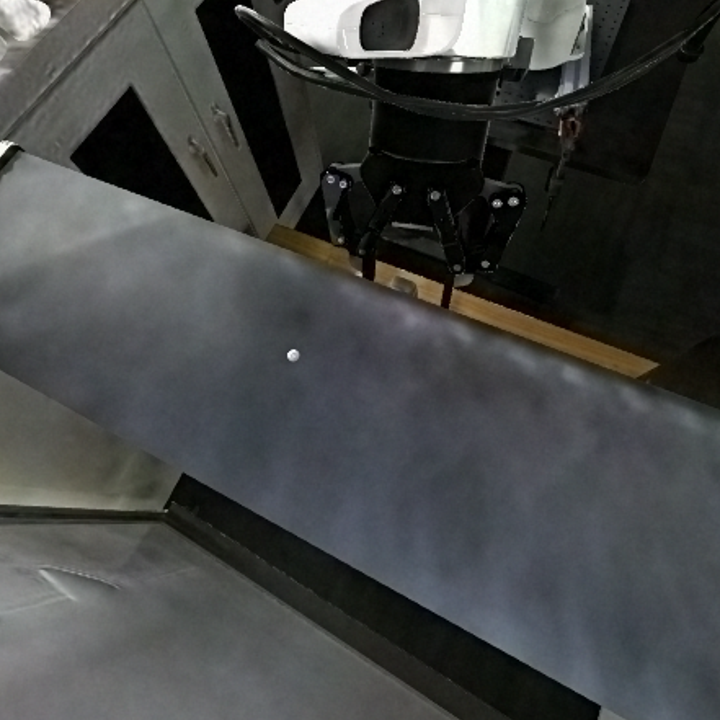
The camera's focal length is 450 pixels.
**Question:** What distance separates the point at x=484, y=141 from the camera in cm? Roughly is fine.
**Answer:** roughly 26 centimetres

**Question:** Need depth of the point at x=175, y=105 from the camera. (in cm) Roughly is fine.
**Answer:** roughly 88 centimetres

**Question:** Compute the norm of the vector from the point at x=185, y=85 to the point at x=520, y=49. (in cm) Roughly is fine.
**Answer:** roughly 90 centimetres

**Question:** depth of the point at x=520, y=49
(in cm) Roughly is fine.
**Answer:** roughly 28 centimetres

**Question:** Report the depth value at the point at x=185, y=85. (in cm) Roughly is fine.
**Answer:** roughly 88 centimetres

**Question:** For the log: distance between the point at x=175, y=105 and the point at x=250, y=193 in cm? Roughly is fine.
**Answer:** roughly 43 centimetres

**Question:** Which one is more in the foreground, the point at x=139, y=26 or the point at x=250, y=193?
**Answer:** the point at x=139, y=26

**Question:** Checking: how far is the point at x=511, y=40 from my camera right now in cm? Roughly is fine.
**Answer:** roughly 21 centimetres

